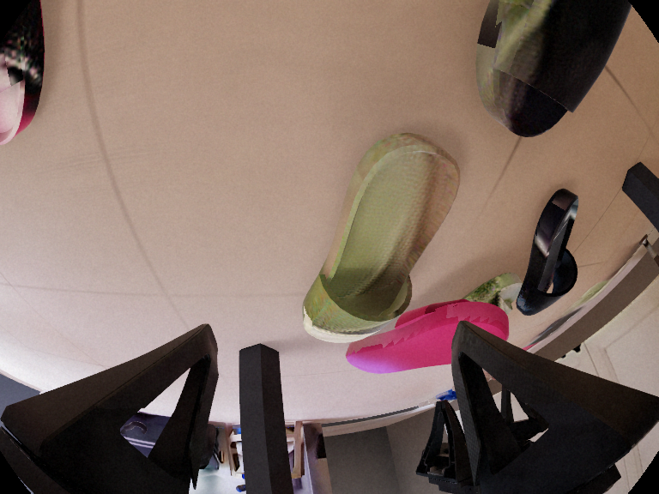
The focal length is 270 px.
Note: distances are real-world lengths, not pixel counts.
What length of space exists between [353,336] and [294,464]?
46.65 inches

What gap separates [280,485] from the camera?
222mm

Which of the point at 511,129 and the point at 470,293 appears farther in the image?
the point at 470,293

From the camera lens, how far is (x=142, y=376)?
0.165 feet

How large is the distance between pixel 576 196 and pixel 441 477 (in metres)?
0.292

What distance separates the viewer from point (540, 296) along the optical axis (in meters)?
0.262

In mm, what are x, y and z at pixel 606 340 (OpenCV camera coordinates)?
(924, 314, 503)

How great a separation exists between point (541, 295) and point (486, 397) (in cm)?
28.2

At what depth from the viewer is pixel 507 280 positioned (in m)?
0.302

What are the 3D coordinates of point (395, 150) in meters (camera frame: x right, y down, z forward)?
(0.037, -0.054, 0.139)

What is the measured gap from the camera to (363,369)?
385 mm

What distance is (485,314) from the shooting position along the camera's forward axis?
21.9 cm

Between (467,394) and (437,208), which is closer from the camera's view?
(467,394)

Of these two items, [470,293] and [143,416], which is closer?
[470,293]

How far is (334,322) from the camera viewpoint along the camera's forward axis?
22.0 centimetres

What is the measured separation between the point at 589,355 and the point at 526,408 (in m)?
0.823

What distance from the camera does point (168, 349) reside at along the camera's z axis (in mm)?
67
